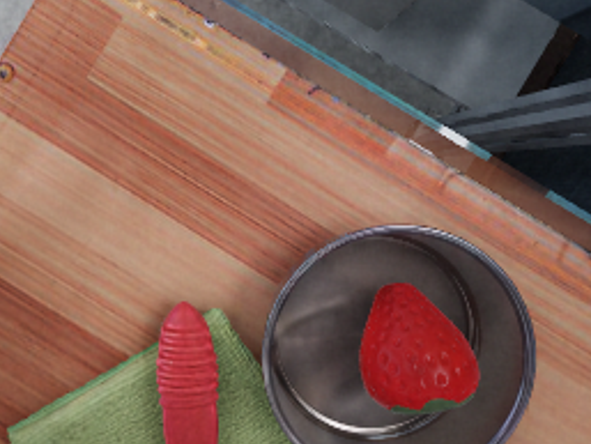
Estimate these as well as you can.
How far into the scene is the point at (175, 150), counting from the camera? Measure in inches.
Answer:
I'd say 7.2 inches.
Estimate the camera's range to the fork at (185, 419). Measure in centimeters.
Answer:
Its depth is about 17.2 centimeters.
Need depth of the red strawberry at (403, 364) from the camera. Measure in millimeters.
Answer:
The camera is 172 millimeters from the red strawberry at (403, 364).
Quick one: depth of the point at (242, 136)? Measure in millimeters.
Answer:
189 millimeters from the camera.
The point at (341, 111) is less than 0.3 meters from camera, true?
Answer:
yes
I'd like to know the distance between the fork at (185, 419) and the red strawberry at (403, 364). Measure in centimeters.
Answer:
I'd say 8.0 centimeters.
